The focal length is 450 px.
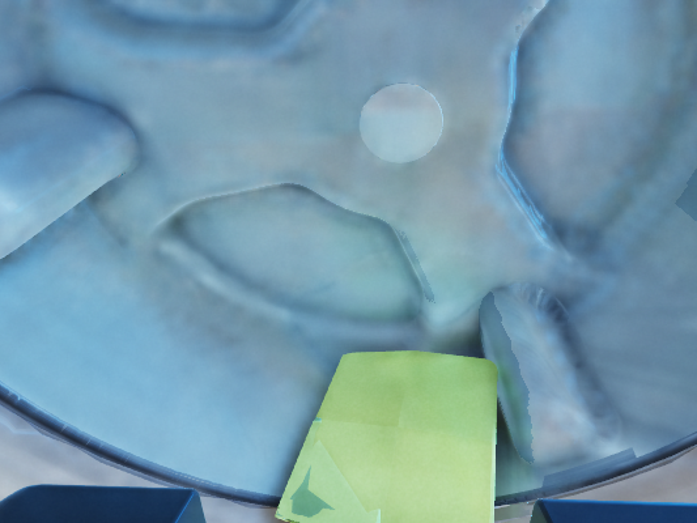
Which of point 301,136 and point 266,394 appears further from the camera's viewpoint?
point 266,394

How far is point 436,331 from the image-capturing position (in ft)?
0.656

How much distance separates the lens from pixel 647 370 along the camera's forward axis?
0.146 m

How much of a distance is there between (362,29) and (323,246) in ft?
0.295

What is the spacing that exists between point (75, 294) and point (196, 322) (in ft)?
0.154

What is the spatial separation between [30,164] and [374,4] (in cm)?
10.1

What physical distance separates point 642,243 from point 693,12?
3.10 inches

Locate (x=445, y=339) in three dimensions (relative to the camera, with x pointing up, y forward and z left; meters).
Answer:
(-0.035, 0.201, -0.044)

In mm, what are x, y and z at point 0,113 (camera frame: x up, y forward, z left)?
(41, 129, 95)

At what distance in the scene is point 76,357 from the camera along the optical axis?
0.469ft

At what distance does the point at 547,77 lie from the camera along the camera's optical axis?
15.1 cm

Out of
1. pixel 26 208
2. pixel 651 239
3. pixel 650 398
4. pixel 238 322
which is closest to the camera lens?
pixel 26 208

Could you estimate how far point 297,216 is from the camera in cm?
18.7

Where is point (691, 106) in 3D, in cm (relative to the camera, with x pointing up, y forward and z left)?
(5.4, 14.9, -11.8)

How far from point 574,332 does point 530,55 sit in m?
0.106

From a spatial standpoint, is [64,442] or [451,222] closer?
[64,442]

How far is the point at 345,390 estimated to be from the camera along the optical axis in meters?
0.177

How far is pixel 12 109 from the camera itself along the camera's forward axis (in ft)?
0.432

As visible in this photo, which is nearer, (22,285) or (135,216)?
(22,285)

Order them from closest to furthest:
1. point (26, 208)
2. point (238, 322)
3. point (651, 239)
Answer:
1. point (26, 208)
2. point (651, 239)
3. point (238, 322)

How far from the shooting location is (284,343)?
203 mm

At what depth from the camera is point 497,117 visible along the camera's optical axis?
0.144m

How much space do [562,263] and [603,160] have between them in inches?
1.66
